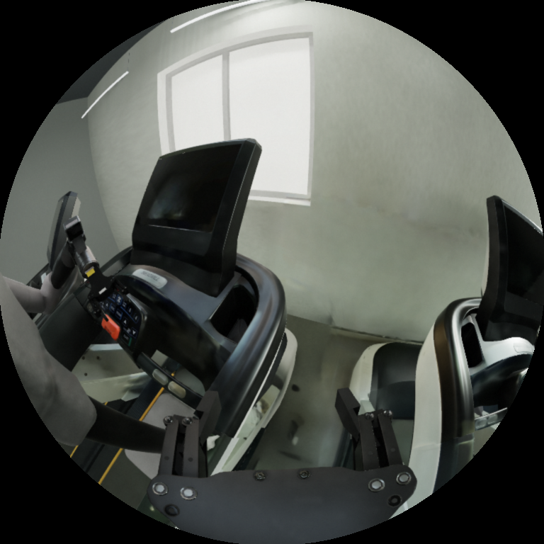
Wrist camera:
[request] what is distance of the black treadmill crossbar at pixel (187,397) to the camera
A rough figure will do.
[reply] around 34 centimeters
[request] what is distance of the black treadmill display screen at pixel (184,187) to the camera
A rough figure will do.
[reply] around 56 centimeters
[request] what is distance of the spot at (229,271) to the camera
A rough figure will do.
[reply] around 57 centimeters
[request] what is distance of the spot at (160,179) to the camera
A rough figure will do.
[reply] around 61 centimeters
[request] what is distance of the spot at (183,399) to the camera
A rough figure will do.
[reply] around 33 centimeters
